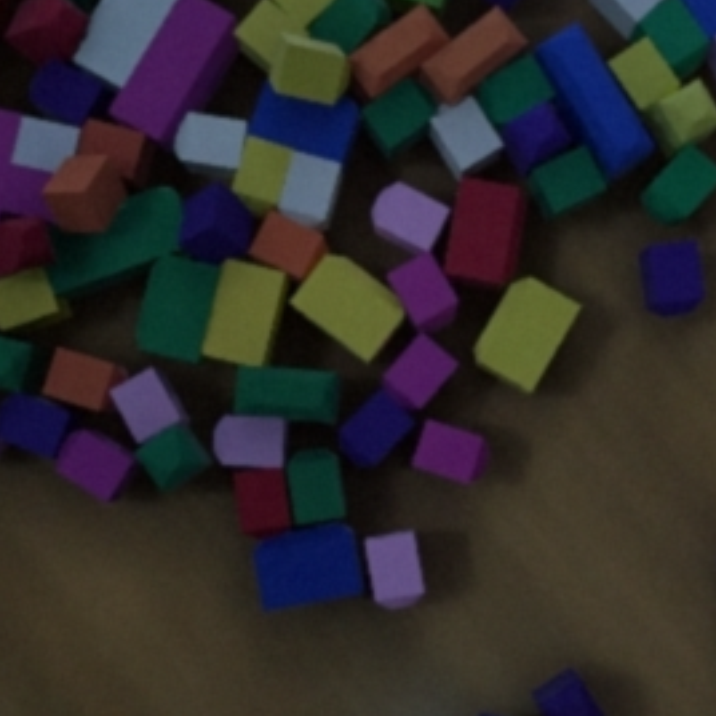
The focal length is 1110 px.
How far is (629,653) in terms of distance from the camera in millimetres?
184

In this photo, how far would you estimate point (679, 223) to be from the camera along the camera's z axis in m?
0.18

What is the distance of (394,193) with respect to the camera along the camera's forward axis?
0.600ft

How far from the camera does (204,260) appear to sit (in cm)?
18.4

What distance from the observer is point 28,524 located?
189 mm

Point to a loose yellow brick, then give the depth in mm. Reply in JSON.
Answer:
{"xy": [14, 295], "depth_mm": 184}

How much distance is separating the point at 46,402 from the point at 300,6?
0.255ft

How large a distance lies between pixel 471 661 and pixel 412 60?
3.93 inches

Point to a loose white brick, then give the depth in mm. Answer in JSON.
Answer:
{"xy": [311, 177], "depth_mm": 184}

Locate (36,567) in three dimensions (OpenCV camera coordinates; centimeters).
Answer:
(-5.4, 3.5, 18.9)

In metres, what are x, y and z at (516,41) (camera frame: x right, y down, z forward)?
(0.026, -0.051, 0.182)

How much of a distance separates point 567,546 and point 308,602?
0.04 meters

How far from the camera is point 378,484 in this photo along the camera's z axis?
0.19 m

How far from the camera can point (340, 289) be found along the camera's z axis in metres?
0.18

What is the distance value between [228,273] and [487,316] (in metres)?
0.04

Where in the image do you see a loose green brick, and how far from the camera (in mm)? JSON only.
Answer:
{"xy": [68, 279], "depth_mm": 184}

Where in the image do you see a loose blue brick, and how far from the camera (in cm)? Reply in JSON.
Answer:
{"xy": [332, 573], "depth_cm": 17.8}

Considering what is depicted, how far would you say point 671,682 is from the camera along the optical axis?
7.21 inches
